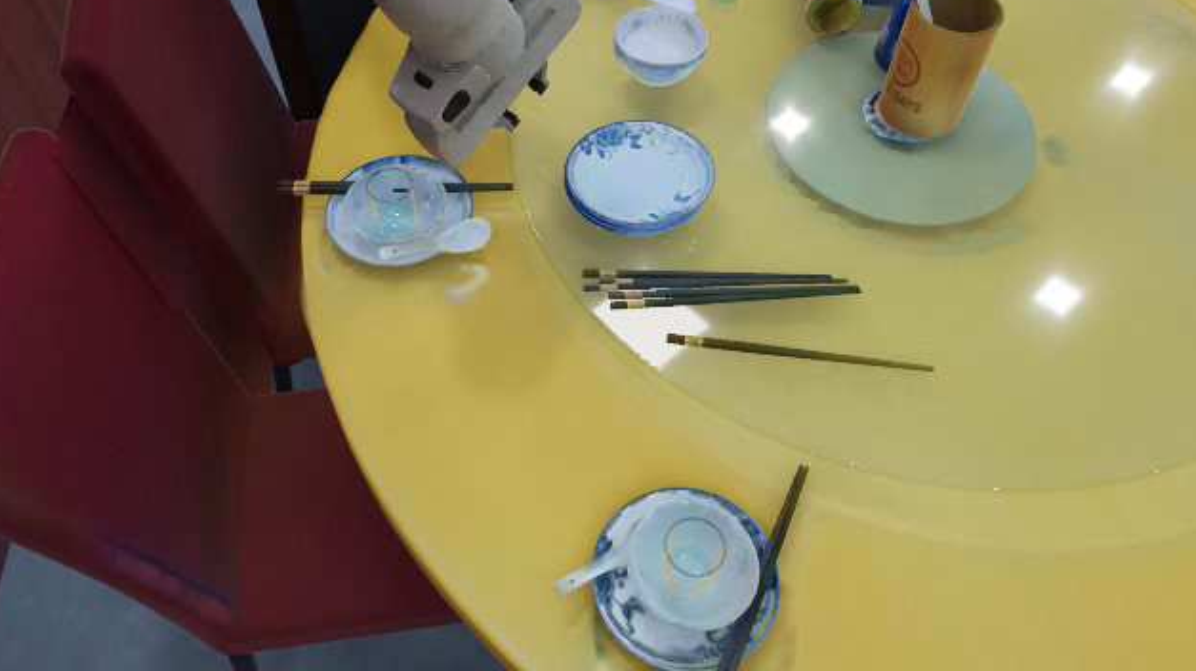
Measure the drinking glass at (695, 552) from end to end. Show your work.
Actual size ≈ 7.2 cm
Edge pixels: (695, 517), (695, 598)
Size in pixels = 598 - 517 = 81 px
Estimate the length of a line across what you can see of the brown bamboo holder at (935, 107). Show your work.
Actual size ≈ 9.5 cm
Edge pixels: (898, 41), (978, 75)
Size in pixels = √((978 - 898)² + (75 - 41)²) = 87 px
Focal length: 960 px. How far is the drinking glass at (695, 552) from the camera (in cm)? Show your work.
Depth = focal length · actual size / size in pixels = 960 · 7.2 / 81 = 85.3 cm
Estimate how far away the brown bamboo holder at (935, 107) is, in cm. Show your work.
Depth = focal length · actual size / size in pixels = 960 · 9.5 / 87 = 104.8 cm
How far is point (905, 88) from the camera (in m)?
1.11
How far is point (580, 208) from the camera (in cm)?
106.0
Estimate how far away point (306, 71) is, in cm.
156.0
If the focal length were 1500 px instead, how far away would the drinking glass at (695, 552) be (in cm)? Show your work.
Depth = focal length · actual size / size in pixels = 1500 · 7.2 / 81 = 133.3 cm
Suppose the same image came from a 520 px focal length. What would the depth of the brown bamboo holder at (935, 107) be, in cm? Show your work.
Depth = focal length · actual size / size in pixels = 520 · 9.5 / 87 = 56.8 cm
